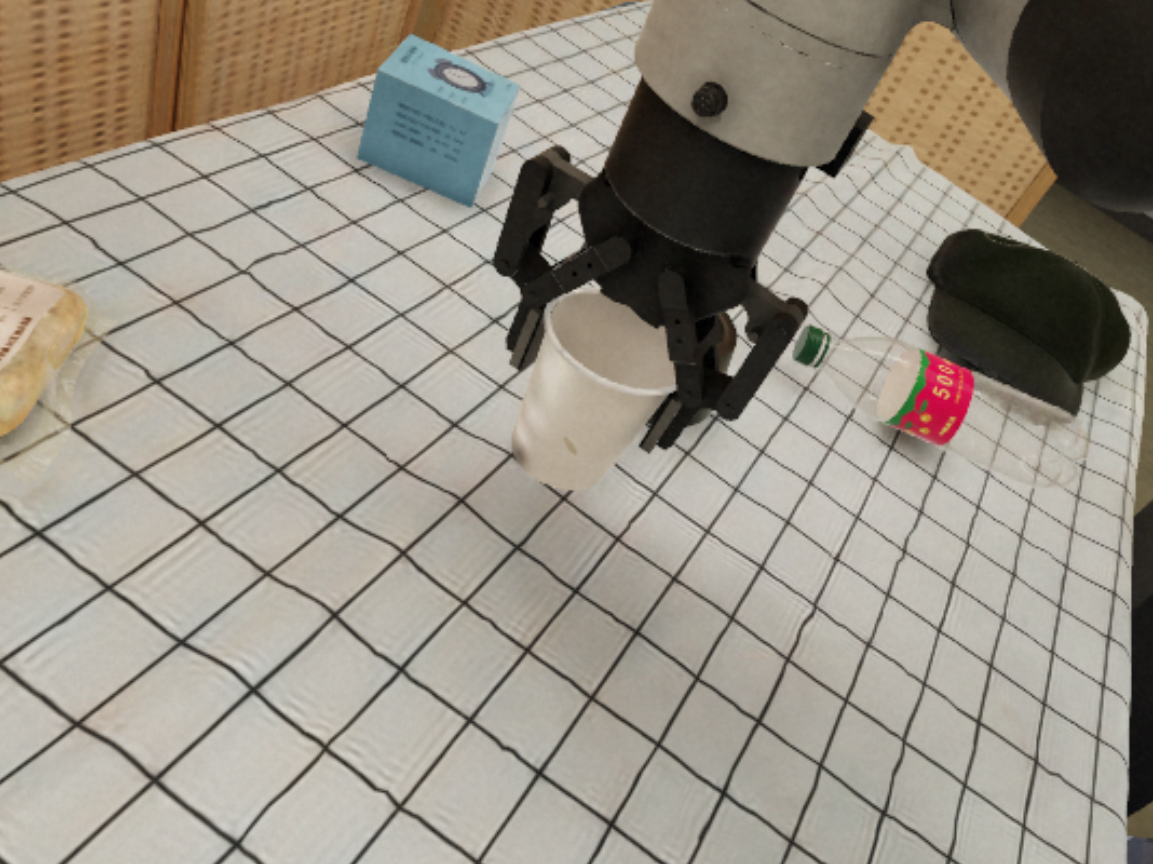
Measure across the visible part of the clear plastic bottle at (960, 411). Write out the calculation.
Physical span ≈ 21.0 cm
Endpoints: (818, 350), (1076, 461)
Span in pixels = sqrt((1076 - 818)^2 + (461 - 350)^2) = 281 px
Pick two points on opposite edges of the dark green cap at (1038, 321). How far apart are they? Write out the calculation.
Physical span ≈ 20.1 cm
Endpoints: (930, 260), (1116, 365)
Span in pixels = sqrt((1116 - 930)^2 + (365 - 260)^2) = 214 px
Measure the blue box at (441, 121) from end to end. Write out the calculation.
Physical span ≈ 9.8 cm
Endpoints: (371, 91), (500, 147)
Span in pixels = sqrt((500 - 371)^2 + (147 - 91)^2) = 141 px
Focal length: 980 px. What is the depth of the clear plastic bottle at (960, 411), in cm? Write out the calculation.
Distance = focal length * physical span / span in pixels = 980 * 21.0 / 281 = 73.2 cm
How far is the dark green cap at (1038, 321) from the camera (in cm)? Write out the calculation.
Distance = focal length * physical span / span in pixels = 980 * 20.1 / 214 = 92.0 cm
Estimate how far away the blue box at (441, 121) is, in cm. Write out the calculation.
Distance = focal length * physical span / span in pixels = 980 * 9.8 / 141 = 68.1 cm
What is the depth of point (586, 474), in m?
0.49
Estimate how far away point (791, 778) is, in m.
0.48
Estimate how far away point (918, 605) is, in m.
0.61
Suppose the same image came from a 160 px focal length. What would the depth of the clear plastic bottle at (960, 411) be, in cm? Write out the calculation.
Distance = focal length * physical span / span in pixels = 160 * 21.0 / 281 = 12.0 cm
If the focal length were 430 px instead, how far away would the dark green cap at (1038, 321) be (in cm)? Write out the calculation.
Distance = focal length * physical span / span in pixels = 430 * 20.1 / 214 = 40.4 cm
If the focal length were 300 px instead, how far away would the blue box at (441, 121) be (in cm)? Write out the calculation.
Distance = focal length * physical span / span in pixels = 300 * 9.8 / 141 = 20.9 cm
